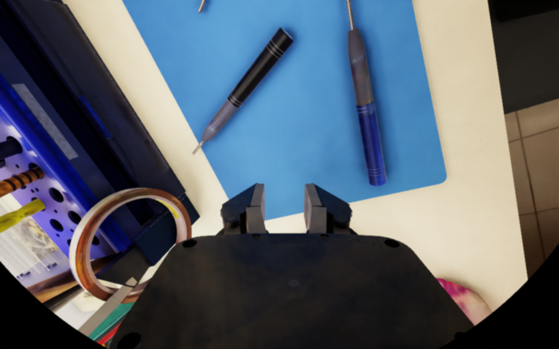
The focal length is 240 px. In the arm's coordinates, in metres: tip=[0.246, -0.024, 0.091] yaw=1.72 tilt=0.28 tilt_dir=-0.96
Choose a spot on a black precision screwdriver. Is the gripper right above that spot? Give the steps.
Black precision screwdriver: pixel (277, 47)
Where the gripper would land: (296, 175)
Gap right in the image ≈ -0.014 m
Gap up in the image ≈ 0.101 m
Image right, in the arm's axes = (cos(yaw), sin(yaw)) = (cos(1.72), sin(1.72)) = (-0.149, 0.989)
Image up, in the arm's axes = (-sin(yaw), cos(yaw)) = (-0.989, -0.149)
Move = gap right * image right + gap up * image up = -0.014 * (-0.149, 0.989) + 0.101 * (-0.989, -0.149) = (-0.098, -0.029) m
Target = tip + move = (0.246, -0.024) + (-0.098, -0.029) = (0.148, -0.053) m
Distance to move = sqrt((-0.098)^2 + (-0.029)^2) = 0.102 m
Lined up (within 0.02 m)? 0.102 >= 0.02, so no
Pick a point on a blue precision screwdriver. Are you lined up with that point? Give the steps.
Blue precision screwdriver: pixel (374, 174)
Where the gripper would land: (296, 175)
Gap right in the image ≈ 0.063 m
Gap up in the image ≈ 0.014 m
Image right, in the arm's axes = (cos(yaw), sin(yaw)) = (cos(1.72), sin(1.72)) = (-0.149, 0.989)
Image up, in the arm's axes = (-sin(yaw), cos(yaw)) = (-0.989, -0.149)
Move = gap right * image right + gap up * image up = 0.063 * (-0.149, 0.989) + 0.014 * (-0.989, -0.149) = (-0.023, 0.060) m
Target = tip + move = (0.246, -0.024) + (-0.023, 0.060) = (0.223, 0.036) m
Distance to move = sqrt((-0.023)^2 + 0.060^2) = 0.064 m
Lined up (within 0.02 m)? 0.064 >= 0.02, so no
